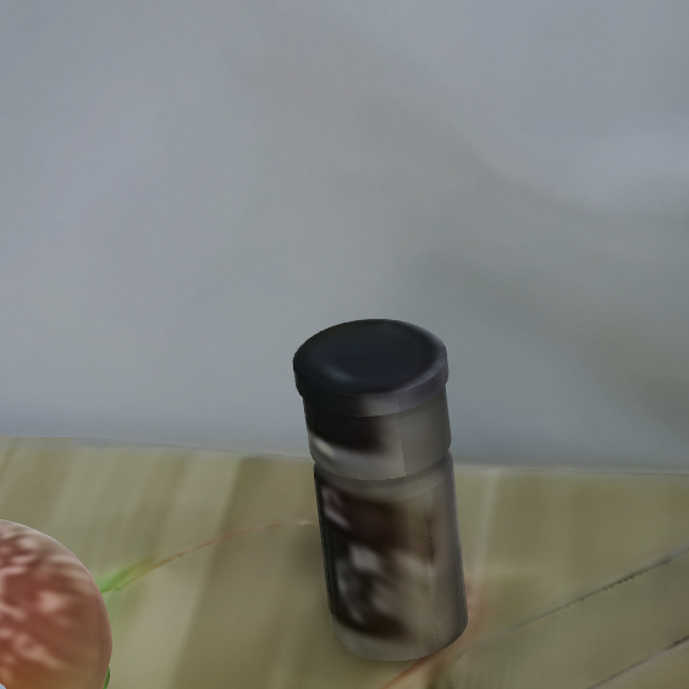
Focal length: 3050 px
The black capped spice jar at pixel x=380, y=578 measures 0.043 meters across.
The camera is separated from the black capped spice jar at pixel x=380, y=578 by 0.928 meters.
